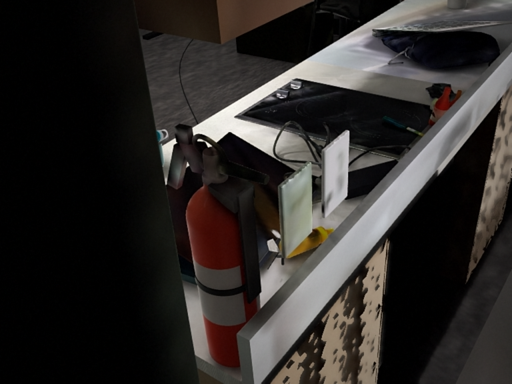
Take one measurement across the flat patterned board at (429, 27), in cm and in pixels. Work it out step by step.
Real size ≈ 38.5 cm
Edge pixels: (372, 35), (484, 21)
Size in pixels = √((484 − 372)² + (35 − 21)²) = 113 px
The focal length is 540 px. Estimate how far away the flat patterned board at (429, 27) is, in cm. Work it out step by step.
Depth = focal length × real size / size in pixels = 540 × 38.5 / 113 = 184.0 cm
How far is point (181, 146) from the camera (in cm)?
67.0
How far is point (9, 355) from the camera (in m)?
0.415
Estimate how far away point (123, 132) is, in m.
0.443
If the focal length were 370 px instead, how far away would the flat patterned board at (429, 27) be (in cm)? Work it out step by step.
Depth = focal length × real size / size in pixels = 370 × 38.5 / 113 = 126.1 cm
